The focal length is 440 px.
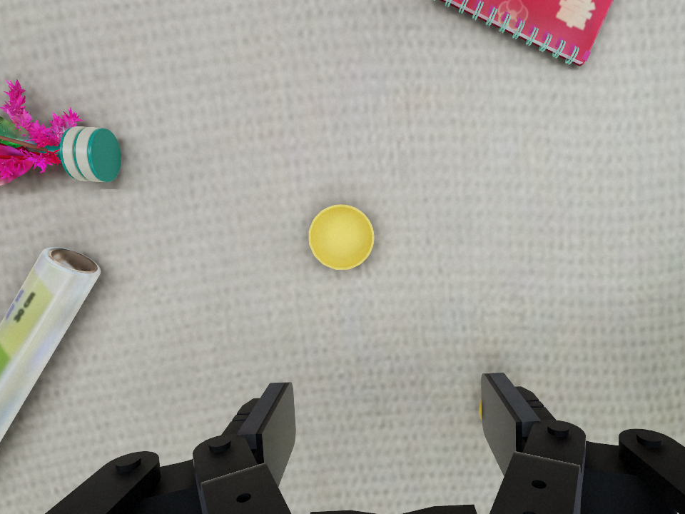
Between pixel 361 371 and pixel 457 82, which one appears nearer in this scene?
pixel 457 82

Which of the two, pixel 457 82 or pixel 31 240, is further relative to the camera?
pixel 31 240

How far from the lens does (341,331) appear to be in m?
0.352

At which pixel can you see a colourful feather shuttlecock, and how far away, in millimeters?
(96,153), 317 millimeters

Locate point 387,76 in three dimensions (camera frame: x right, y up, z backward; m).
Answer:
(0.034, 0.135, -0.326)

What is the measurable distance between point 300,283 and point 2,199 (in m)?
0.232

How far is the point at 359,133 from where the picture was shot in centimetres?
33.3

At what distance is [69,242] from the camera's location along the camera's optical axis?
360 mm

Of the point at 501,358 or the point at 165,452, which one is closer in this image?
the point at 501,358

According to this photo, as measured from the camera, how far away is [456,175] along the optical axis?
1.084 feet

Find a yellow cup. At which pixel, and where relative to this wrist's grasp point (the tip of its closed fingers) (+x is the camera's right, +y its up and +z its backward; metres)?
(342, 229), offset (-0.015, 0.071, -0.190)

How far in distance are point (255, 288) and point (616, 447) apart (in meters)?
0.287

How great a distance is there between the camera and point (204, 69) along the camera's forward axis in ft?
1.104

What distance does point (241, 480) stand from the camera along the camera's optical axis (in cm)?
8.5

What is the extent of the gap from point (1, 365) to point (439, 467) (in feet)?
1.093

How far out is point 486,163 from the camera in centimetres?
32.7

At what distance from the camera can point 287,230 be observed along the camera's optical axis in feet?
1.134

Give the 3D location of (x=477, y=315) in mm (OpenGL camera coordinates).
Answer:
(108, -47, -342)

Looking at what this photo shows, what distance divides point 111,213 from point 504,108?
1.011 ft
